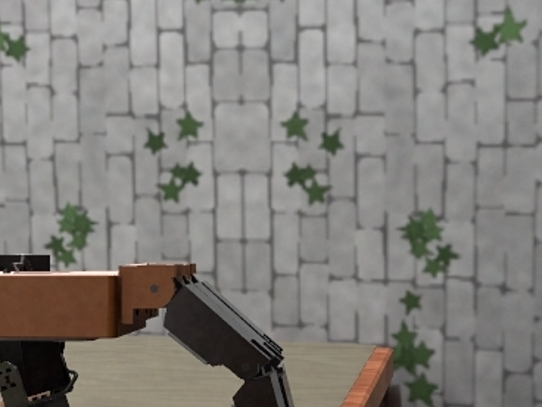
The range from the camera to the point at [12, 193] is 5.2 feet.
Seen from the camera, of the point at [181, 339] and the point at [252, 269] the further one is the point at [252, 269].
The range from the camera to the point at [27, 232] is 5.2 feet.
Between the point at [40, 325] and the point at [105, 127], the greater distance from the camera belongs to the point at [105, 127].
